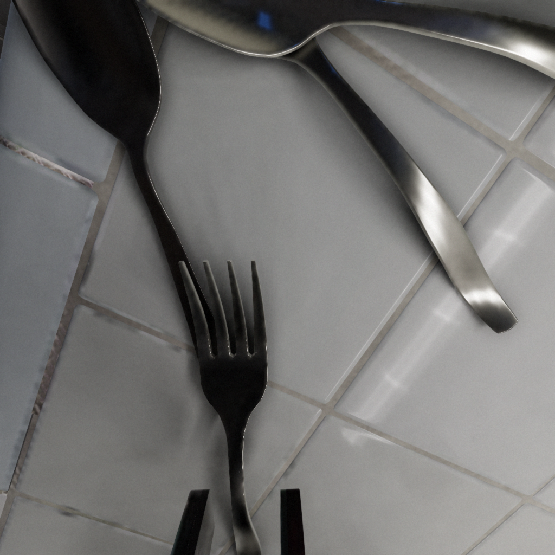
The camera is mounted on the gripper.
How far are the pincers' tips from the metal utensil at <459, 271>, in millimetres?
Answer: Looks like 112 mm.
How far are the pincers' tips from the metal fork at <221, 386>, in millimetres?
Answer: Looks like 44 mm.
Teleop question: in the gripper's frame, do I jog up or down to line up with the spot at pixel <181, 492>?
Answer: To aim directly at the spot at pixel <181, 492>, the end effector must shift, in its own frame, down.
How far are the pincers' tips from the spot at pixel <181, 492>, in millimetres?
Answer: Looks like 47 mm.
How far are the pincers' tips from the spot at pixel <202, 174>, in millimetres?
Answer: Looks like 117 mm.
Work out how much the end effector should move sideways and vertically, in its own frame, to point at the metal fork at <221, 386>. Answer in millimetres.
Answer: The gripper should go 9 mm to the left and 40 mm up.
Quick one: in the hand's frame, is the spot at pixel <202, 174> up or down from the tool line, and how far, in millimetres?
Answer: The gripper's vertical error to the spot at pixel <202, 174>, expressed in its own frame, is 114 mm up.
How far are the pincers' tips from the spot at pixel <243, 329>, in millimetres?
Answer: Looks like 66 mm.
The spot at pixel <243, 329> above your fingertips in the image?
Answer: Yes.
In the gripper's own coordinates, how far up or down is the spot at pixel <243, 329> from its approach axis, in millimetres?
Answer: The gripper's vertical error to the spot at pixel <243, 329>, expressed in its own frame, is 64 mm up.
